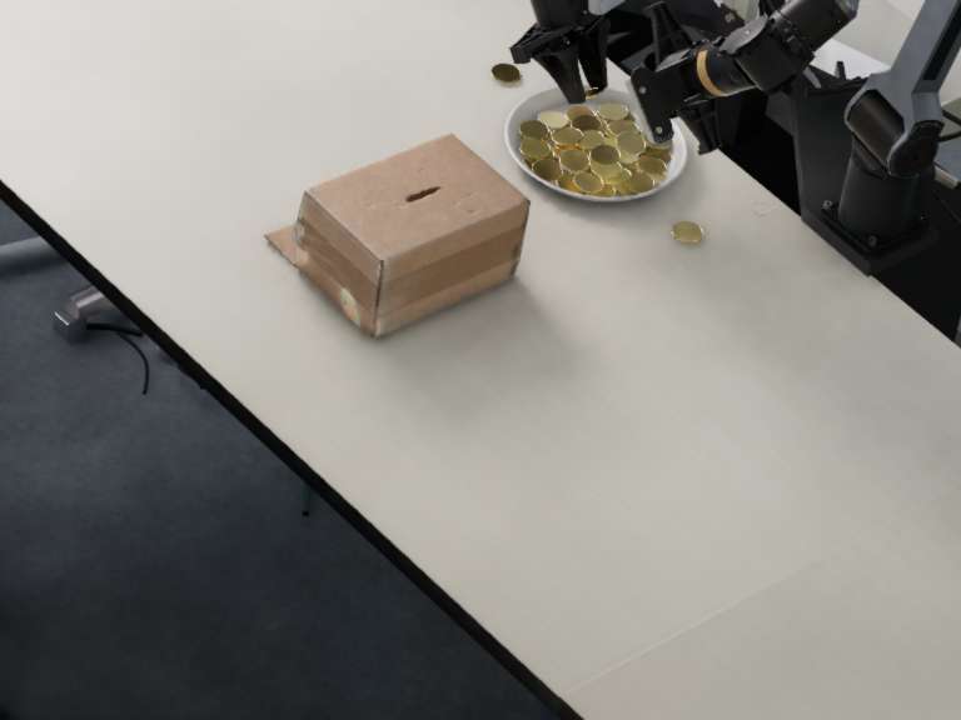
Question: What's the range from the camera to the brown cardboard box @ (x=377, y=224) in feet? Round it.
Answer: Roughly 14 ft

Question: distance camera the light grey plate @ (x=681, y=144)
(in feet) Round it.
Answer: Roughly 15 ft

